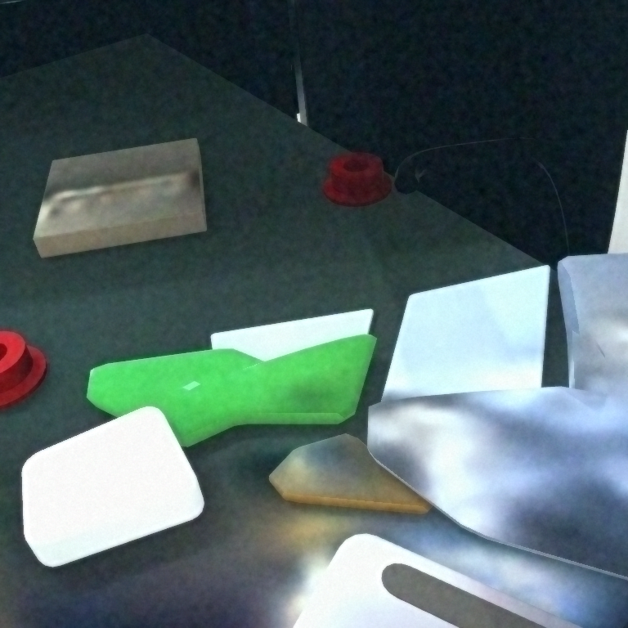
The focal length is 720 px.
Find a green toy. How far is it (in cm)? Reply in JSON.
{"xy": [315, 378], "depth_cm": 24.8}
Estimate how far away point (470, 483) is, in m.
0.209
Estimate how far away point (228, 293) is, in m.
0.307
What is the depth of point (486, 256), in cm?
31.0
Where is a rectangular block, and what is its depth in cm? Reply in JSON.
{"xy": [122, 210], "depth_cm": 34.3}
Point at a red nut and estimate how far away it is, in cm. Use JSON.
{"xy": [362, 172], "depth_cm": 34.8}
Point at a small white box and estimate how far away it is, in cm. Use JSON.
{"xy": [135, 450], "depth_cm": 22.5}
